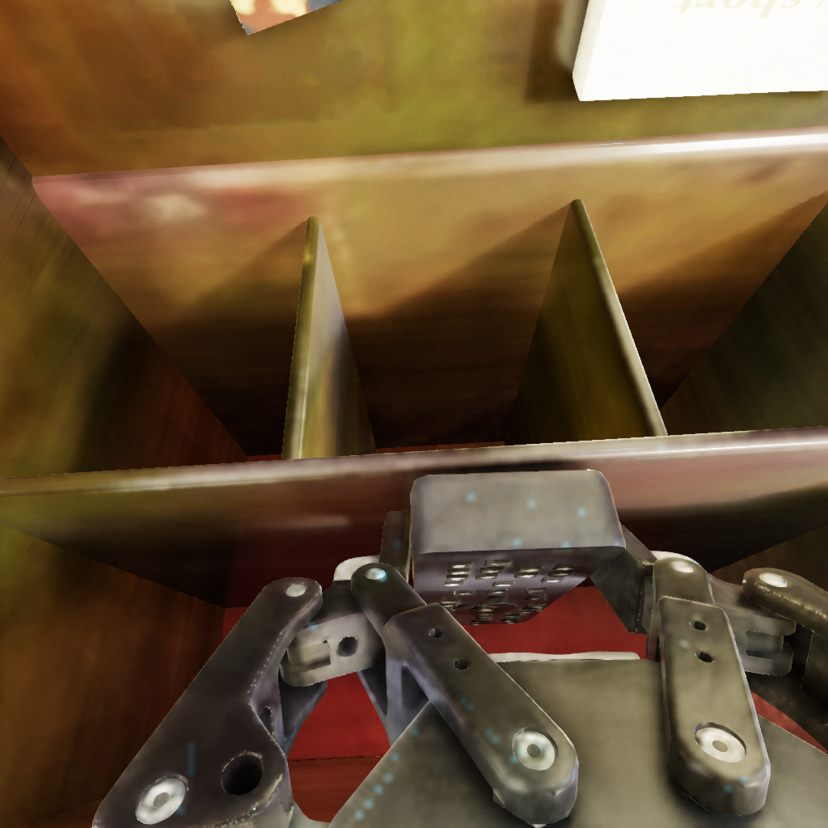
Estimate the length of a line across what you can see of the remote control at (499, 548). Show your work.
Real span ≈ 5.6 cm
Edges: (411, 551), (625, 544)
Apparent span = √((625 − 411)² + (551 − 544)²) = 214 px
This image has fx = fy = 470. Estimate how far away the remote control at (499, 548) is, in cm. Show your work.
Depth = focal length × real span ÷ apparent span = 470 × 5.6 ÷ 214 = 12.3 cm
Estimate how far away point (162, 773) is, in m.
0.06
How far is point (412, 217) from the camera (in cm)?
21.8
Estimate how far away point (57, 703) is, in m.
0.20
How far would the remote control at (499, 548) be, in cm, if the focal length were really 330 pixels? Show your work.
Depth = focal length × real span ÷ apparent span = 330 × 5.6 ÷ 214 = 8.6 cm
